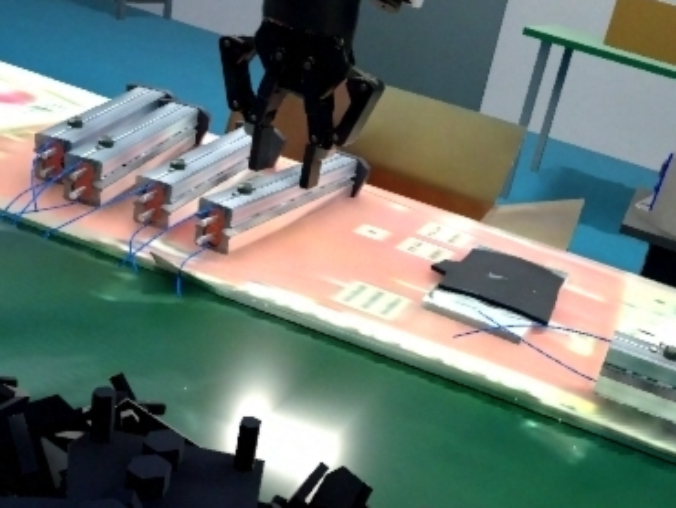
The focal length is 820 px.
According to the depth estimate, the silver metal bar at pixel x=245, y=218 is 25 inches from the camera.
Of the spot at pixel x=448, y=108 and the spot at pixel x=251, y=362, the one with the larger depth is the spot at pixel x=448, y=108.
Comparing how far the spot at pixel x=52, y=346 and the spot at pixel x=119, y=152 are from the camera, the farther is the spot at pixel x=119, y=152.
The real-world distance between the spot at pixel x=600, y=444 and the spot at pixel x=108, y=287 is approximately 13 inches.
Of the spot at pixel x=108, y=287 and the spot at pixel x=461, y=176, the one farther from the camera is the spot at pixel x=461, y=176.
